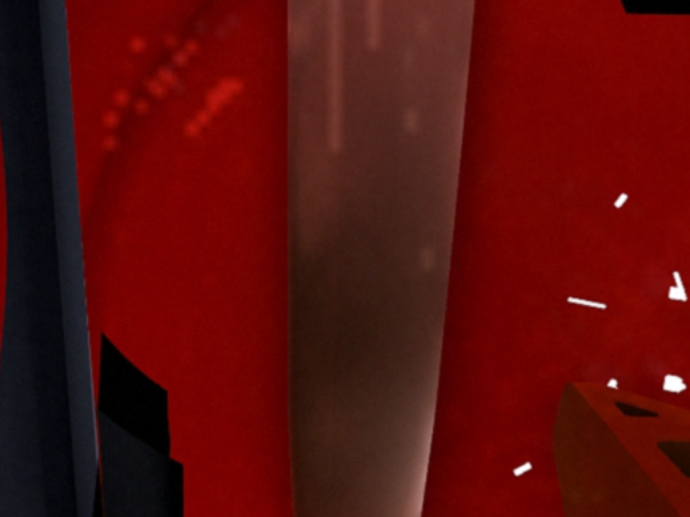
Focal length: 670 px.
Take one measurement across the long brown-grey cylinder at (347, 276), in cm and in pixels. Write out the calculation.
Real size ≈ 2.8 cm
Endpoints: (288, 276), (448, 276)
Apparent size = 448 - 288 = 160 px
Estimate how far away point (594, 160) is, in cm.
12.7
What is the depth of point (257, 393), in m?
0.147
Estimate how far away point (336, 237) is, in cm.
10.6
